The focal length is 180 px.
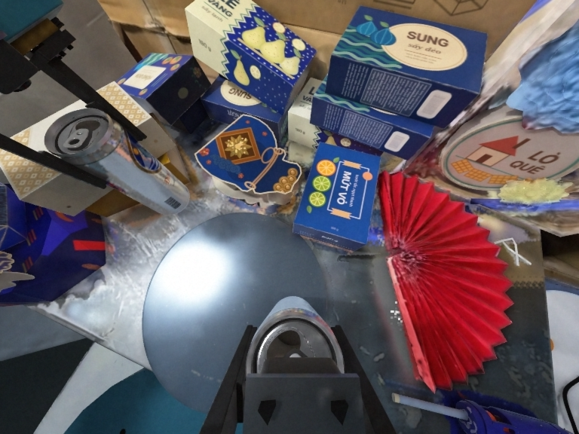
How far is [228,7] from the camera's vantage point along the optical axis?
0.248 meters

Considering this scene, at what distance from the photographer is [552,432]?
181 millimetres

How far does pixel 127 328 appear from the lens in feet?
0.789

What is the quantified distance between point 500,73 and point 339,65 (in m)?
0.149

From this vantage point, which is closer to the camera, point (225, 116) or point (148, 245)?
point (148, 245)

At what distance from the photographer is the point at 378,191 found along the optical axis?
306 mm

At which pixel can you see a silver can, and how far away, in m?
[130, 168], 0.174 m

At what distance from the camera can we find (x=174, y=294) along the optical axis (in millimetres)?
250

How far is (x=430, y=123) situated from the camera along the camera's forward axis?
0.713ft

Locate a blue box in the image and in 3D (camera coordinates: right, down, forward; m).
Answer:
(408, 139), at (0.149, -0.097, 0.226)

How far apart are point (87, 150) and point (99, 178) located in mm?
35

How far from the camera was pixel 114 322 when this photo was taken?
0.243 metres

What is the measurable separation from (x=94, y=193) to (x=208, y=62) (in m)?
0.247

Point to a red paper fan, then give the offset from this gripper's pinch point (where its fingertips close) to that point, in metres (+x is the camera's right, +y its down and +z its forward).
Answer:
(433, 232), offset (0.212, -0.066, 0.141)

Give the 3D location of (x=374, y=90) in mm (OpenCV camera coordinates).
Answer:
(99, -147, 212)

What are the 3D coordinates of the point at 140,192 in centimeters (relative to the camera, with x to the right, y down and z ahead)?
(-16.4, -2.7, 20.1)

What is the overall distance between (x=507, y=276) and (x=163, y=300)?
48.2cm

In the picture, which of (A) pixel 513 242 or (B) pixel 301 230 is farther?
(A) pixel 513 242

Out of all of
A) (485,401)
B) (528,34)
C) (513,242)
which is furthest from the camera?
(513,242)

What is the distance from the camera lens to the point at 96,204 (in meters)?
0.264
